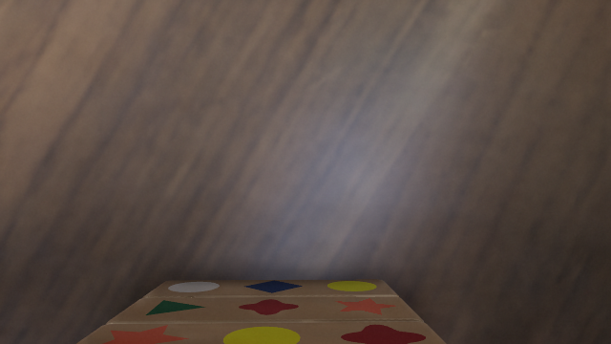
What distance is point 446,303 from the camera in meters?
0.115

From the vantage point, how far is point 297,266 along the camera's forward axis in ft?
0.376

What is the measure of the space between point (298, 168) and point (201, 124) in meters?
0.027

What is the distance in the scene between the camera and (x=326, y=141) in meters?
0.116

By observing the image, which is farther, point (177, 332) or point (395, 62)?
point (395, 62)

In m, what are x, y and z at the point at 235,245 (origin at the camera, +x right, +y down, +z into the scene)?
(-0.018, 0.019, 0.114)

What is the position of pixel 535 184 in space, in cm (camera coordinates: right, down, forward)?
(6.0, 0.3, 11.7)

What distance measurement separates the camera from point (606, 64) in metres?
0.119

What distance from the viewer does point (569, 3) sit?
0.120 meters

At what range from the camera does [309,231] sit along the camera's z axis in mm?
115

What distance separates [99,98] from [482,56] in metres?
0.101

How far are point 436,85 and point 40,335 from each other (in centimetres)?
12.0

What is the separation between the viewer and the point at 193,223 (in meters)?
0.114

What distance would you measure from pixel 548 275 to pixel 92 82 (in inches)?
5.07

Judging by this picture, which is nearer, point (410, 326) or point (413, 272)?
point (410, 326)

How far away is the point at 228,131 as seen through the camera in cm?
11.6

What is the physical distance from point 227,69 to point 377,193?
0.167 ft

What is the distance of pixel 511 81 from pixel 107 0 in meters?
0.108

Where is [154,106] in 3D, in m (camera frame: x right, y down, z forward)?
(-0.039, -0.017, 0.115)

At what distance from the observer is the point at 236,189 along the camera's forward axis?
115 mm

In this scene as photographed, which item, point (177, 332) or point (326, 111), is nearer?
point (177, 332)
